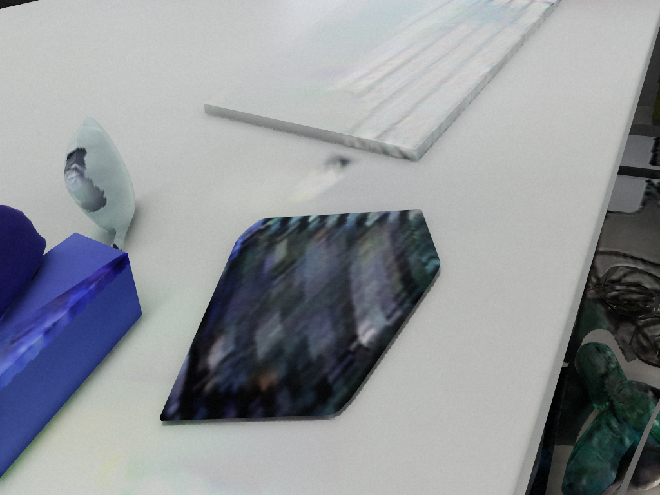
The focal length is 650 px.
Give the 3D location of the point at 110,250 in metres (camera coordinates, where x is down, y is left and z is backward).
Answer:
(0.001, 0.071, -0.211)

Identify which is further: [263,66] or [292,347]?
[263,66]

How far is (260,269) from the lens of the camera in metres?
0.236

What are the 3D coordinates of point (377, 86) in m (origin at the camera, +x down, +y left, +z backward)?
(-0.102, -0.030, -0.417)

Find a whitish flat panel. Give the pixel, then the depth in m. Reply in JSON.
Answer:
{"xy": [382, 103], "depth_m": 0.386}

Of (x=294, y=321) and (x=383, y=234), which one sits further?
(x=383, y=234)

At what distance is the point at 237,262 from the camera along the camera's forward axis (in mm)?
242

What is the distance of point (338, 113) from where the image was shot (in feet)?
1.228

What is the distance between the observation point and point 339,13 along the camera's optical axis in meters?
0.644

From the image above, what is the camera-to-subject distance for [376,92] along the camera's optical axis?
0.406 m

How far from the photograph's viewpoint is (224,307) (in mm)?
217

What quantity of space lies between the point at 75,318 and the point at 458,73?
32.3cm

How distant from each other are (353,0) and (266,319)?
57.5 centimetres

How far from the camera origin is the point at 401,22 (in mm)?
589

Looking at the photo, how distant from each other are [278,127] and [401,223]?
140 mm

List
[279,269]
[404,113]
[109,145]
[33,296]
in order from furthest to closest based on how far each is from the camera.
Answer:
[404,113]
[109,145]
[279,269]
[33,296]

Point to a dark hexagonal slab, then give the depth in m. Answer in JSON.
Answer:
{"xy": [312, 326], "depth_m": 0.204}

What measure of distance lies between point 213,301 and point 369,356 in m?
0.060

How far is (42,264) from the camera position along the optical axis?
0.206 metres
